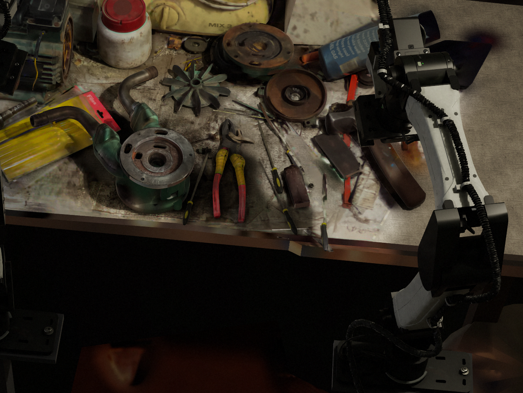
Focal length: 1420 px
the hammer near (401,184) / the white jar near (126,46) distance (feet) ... 1.7
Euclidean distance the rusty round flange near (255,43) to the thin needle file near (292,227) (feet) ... 1.2
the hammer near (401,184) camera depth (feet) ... 7.6
